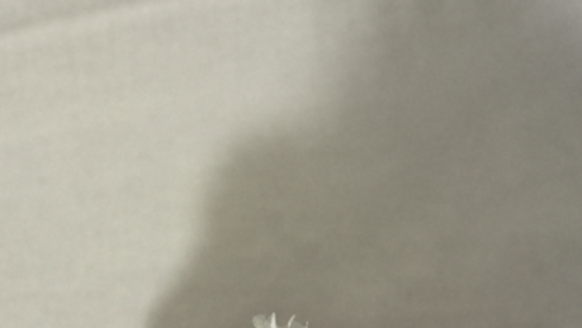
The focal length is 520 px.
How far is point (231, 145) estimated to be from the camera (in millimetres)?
128

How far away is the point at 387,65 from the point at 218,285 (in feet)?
0.21

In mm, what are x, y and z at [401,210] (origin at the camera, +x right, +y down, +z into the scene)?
(25, 11, 119)

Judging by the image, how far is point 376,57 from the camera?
0.409ft

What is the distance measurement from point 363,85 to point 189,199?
5.0cm

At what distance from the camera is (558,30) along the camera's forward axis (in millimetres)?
119

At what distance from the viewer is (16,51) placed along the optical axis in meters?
0.14

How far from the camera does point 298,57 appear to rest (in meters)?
0.13

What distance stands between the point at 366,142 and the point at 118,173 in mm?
63

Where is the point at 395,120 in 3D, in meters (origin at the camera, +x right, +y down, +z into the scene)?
(0.024, -0.010, 0.122)

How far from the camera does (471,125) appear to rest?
11.9cm

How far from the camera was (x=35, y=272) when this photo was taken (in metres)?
0.13

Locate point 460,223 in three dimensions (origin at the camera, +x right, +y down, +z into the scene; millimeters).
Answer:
(37, 13, 117)

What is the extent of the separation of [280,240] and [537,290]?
0.06m

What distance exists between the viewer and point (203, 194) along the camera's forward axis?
12.7 centimetres

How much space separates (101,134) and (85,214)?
0.02 metres

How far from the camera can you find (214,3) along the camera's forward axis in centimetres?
13.3
